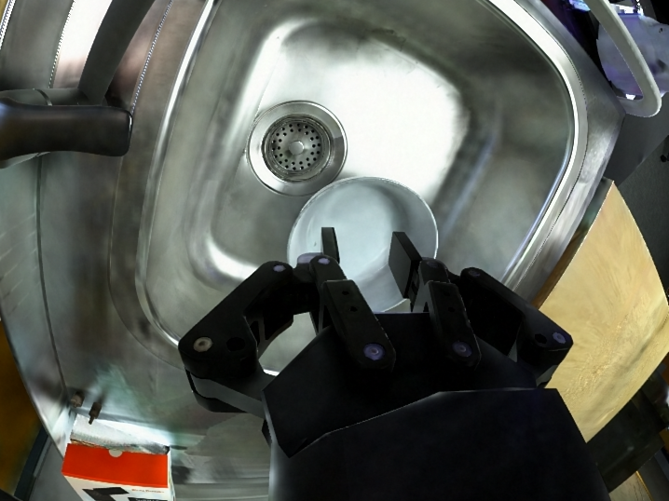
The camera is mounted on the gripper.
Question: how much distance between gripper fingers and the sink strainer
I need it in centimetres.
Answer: Approximately 24.6cm.

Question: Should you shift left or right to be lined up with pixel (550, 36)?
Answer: Right.

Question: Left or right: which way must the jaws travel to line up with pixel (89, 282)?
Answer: Left.

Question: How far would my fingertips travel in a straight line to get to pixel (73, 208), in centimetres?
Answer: Approximately 23.6cm.

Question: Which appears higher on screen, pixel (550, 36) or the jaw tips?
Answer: Pixel (550, 36).

